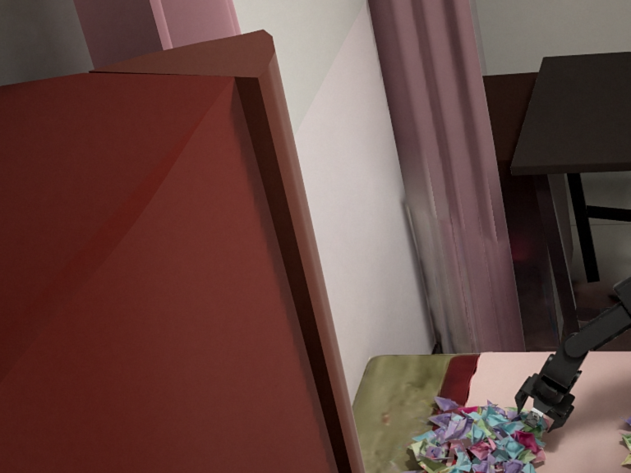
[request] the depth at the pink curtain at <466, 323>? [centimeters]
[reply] Its depth is about 425 centimeters.
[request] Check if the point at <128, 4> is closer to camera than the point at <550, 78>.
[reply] Yes
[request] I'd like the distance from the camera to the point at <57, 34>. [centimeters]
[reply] The camera is 231 centimeters from the point at <57, 34>.
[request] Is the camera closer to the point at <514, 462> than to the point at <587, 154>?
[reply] Yes
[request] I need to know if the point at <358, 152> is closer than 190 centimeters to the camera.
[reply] No
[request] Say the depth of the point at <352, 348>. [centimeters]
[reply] Maybe 364 centimeters.
